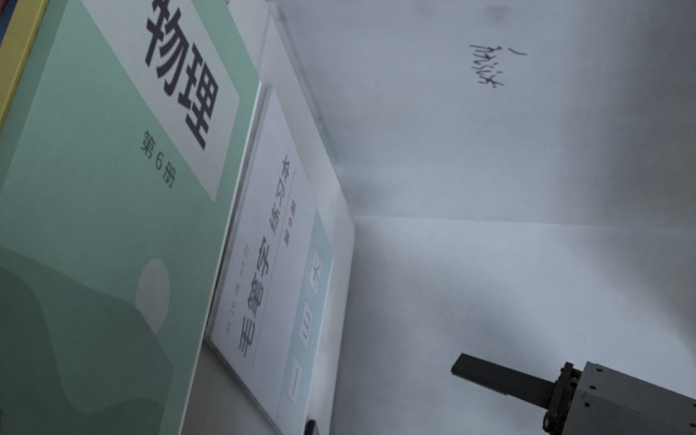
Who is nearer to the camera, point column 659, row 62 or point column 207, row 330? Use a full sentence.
From the camera's viewpoint, the closer of point column 659, row 62 and point column 207, row 330 is point column 207, row 330.
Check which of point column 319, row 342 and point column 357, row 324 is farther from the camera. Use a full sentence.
Of the pair point column 319, row 342 and point column 357, row 324, the one farther out is point column 357, row 324.
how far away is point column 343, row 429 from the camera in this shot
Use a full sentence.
Point column 343, row 429 appears at a camera distance of 89.8 centimetres.
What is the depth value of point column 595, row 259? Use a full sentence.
Point column 595, row 259 has a depth from the camera of 92.7 centimetres.
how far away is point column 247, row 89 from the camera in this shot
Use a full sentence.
Looking through the camera, point column 247, row 89 is about 44.7 centimetres away.
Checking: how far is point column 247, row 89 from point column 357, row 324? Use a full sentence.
The direct distance between point column 247, row 89 and point column 357, row 324 works out to 53.9 centimetres.
